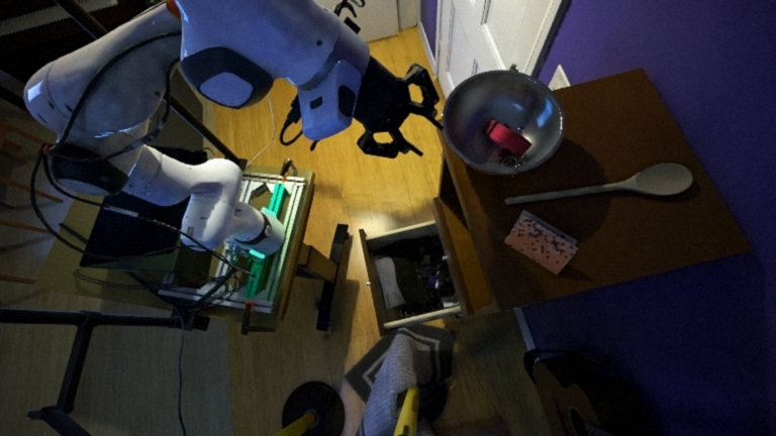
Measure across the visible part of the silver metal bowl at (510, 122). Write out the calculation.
Actual size ≈ 19.6 cm
Endpoints: (441, 122), (565, 122)
Apparent size = 565 - 441 = 124 px
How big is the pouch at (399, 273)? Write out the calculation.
Actual size ≈ 18.0 cm
Endpoints: (394, 251), (406, 301)
Apparent size = √((406 - 394)² + (301 - 251)²) = 51 px
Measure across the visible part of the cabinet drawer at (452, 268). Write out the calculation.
Actual size ≈ 33.9 cm
Endpoints: (433, 203), (467, 315)
Apparent size = √((467 - 433)² + (315 - 203)²) = 117 px
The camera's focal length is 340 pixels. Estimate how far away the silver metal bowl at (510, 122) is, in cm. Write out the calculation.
Distance = focal length · actual size / apparent size = 340 · 19.6 / 124 = 53.7 cm
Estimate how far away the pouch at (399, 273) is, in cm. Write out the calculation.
Distance = focal length · actual size / apparent size = 340 · 18.0 / 51 = 120.0 cm
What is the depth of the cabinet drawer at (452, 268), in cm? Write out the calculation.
Distance = focal length · actual size / apparent size = 340 · 33.9 / 117 = 98.5 cm
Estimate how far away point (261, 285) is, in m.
1.226
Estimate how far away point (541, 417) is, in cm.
174.9
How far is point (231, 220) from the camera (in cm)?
92.4
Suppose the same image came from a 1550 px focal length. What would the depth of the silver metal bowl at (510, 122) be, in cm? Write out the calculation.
Distance = focal length · actual size / apparent size = 1550 · 19.6 / 124 = 245.0 cm
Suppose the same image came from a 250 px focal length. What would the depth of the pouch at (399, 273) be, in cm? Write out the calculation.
Distance = focal length · actual size / apparent size = 250 · 18.0 / 51 = 88.2 cm
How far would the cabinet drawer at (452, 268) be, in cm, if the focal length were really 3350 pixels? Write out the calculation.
Distance = focal length · actual size / apparent size = 3350 · 33.9 / 117 = 970.6 cm
